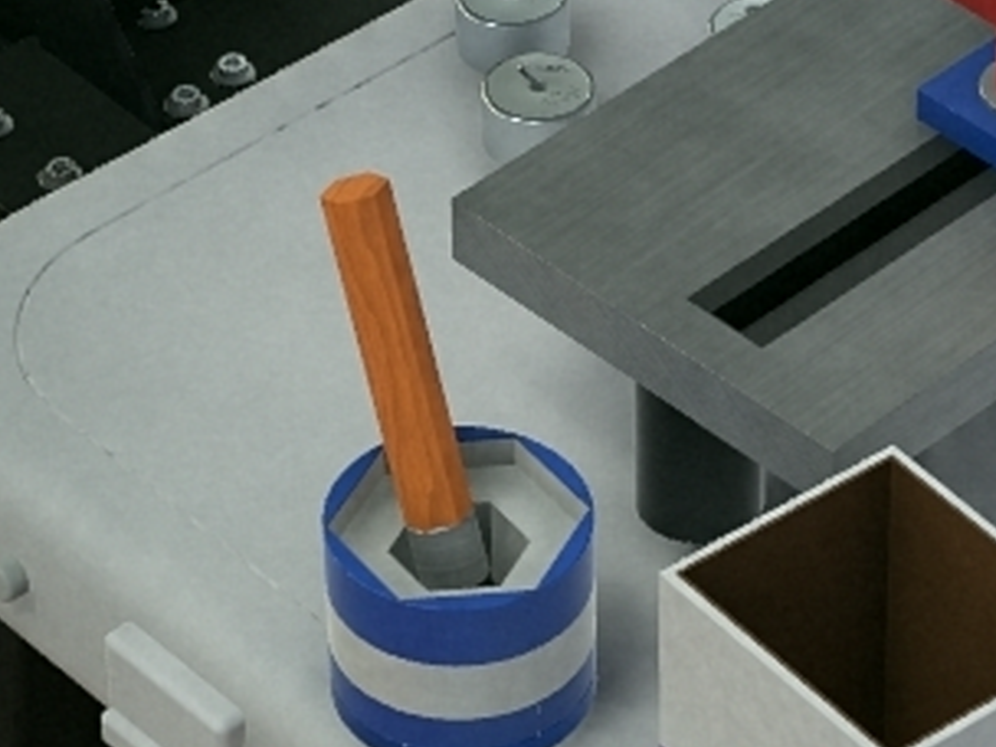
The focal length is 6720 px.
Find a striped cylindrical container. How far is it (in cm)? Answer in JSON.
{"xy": [447, 692], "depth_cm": 127.9}
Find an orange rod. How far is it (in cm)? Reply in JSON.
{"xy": [407, 443], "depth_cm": 127.8}
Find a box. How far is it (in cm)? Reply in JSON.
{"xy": [869, 676], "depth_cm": 128.4}
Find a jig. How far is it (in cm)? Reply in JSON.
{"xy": [853, 152], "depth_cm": 134.3}
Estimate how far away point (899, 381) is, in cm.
129.1
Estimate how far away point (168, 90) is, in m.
1.73
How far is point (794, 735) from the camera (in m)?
1.21
